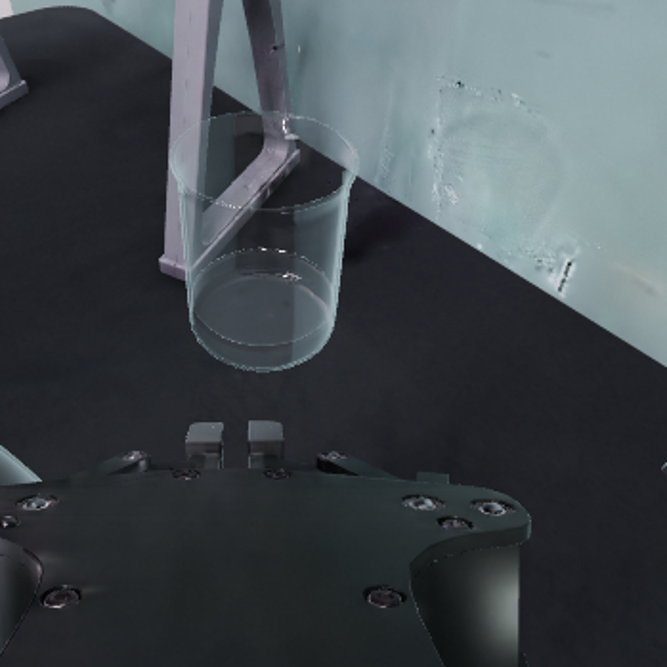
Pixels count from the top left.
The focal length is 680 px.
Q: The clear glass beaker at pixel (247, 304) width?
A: 8.2 centimetres.
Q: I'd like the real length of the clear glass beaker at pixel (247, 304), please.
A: 14.3 centimetres.
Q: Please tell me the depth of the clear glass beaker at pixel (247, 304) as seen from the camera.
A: 34.5 centimetres.
